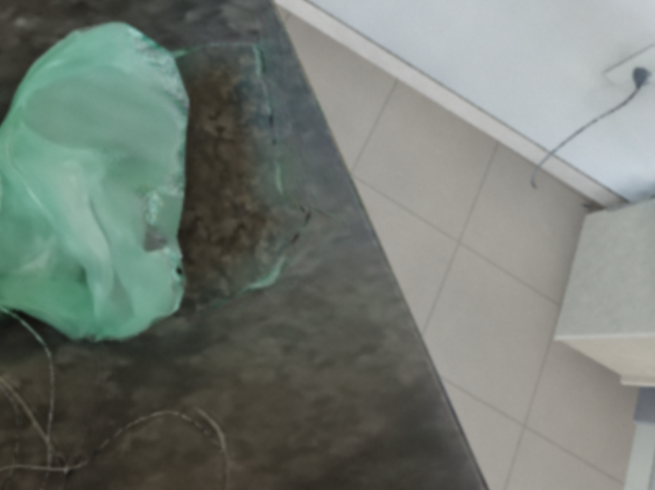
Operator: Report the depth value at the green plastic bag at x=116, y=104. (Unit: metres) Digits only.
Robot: 0.338
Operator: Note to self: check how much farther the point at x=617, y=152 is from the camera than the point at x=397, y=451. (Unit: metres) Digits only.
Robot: 0.984
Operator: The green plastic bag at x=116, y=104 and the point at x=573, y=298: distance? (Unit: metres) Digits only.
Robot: 1.351
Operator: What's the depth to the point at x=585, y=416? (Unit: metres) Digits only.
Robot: 1.462
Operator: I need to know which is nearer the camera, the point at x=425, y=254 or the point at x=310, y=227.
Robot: point at x=310, y=227
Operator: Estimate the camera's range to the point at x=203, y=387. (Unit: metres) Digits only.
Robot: 0.382
